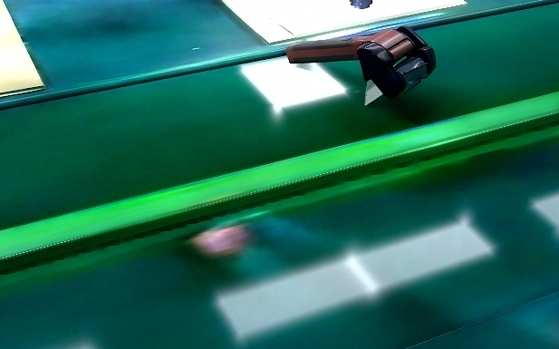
I'd like the distance from the camera to the spot at (278, 278). Give it in feet. Reply in plain English.
Looks like 3.7 feet.
10 feet — is the spot at (540, 46) closer than that to the camera?
Yep.
I need the depth offset of the spot at (205, 12) relative to the spot at (323, 343), please. Give it in feet. Reply in plain English.
That's about 2.3 feet.
Is the distance from the camera to the spot at (351, 4) greater than the distance to the spot at (71, 183)?
Yep.
Where along the depth axis is the spot at (174, 218), counting from the camera (feet)? Reply in plain English.
About 3.9 feet.
